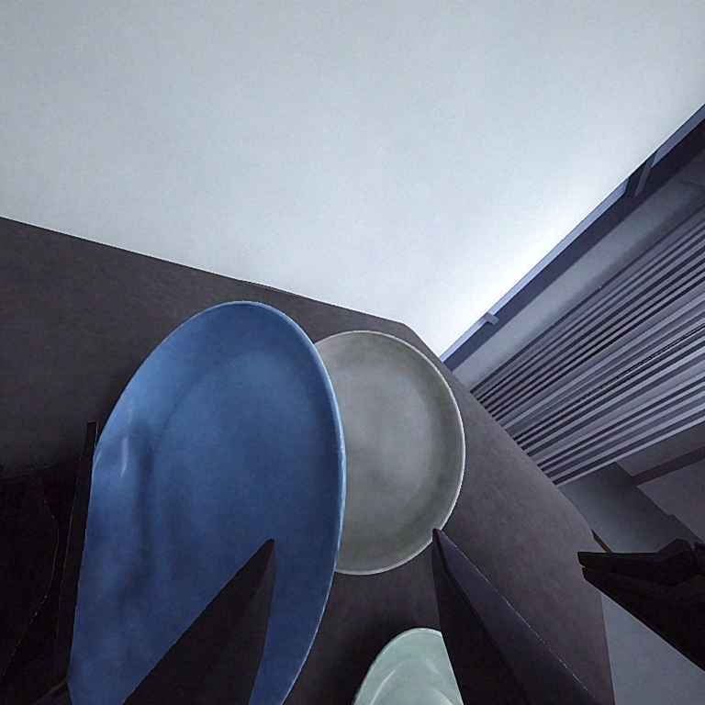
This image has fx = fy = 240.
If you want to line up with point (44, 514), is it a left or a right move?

Point (44, 514)? left.

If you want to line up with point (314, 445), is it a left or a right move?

Point (314, 445)? left.

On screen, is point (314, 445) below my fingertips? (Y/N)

N.

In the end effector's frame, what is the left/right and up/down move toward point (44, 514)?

In the end effector's frame, pointing the fingers straight at point (44, 514) calls for a shift of 17.6 cm left and 4.3 cm down.

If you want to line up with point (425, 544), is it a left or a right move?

Point (425, 544)? right.

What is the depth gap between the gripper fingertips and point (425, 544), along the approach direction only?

Roughly 8.4 cm ahead of the tips.

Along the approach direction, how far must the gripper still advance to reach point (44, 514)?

6.4 cm along the approach axis.

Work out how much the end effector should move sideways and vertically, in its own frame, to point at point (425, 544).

The gripper should go 4.8 cm right and 8.2 cm down.

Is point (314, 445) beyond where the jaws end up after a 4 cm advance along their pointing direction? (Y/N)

Y

